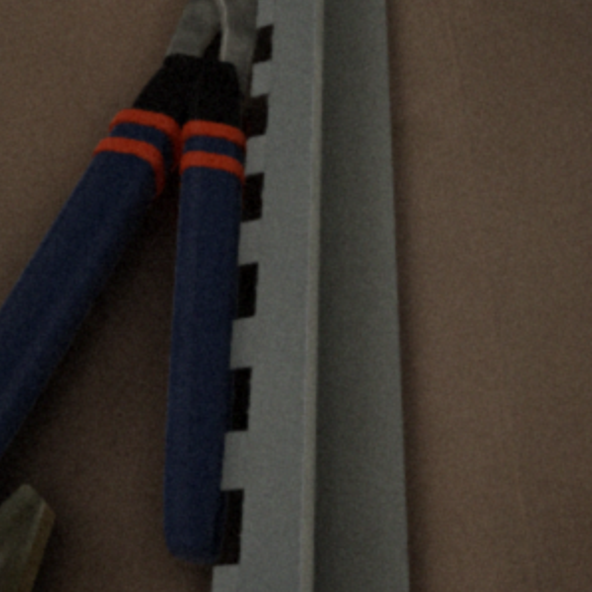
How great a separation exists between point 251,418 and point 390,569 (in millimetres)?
49

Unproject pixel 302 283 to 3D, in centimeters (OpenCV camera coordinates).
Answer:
(0.2, -0.3, 21.2)

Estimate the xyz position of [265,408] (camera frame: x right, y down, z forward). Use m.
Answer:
(-0.007, 0.027, 0.194)

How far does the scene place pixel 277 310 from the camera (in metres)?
0.208

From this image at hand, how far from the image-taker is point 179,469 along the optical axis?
186mm

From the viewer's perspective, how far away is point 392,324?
0.230 meters

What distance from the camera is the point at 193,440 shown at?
0.189 metres

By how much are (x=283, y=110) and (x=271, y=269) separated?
5.7 centimetres

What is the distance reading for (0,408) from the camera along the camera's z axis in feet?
0.631

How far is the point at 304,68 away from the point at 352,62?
0.124ft

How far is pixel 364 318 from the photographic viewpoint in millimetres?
231

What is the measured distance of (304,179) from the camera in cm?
23.0

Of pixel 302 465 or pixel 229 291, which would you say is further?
pixel 229 291

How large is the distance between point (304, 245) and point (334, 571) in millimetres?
83

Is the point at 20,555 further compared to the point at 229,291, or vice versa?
the point at 229,291

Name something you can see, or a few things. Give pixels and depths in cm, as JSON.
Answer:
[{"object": "long notched metal strip", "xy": [322, 138], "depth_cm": 26.8}]

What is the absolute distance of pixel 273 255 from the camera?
8.57 inches
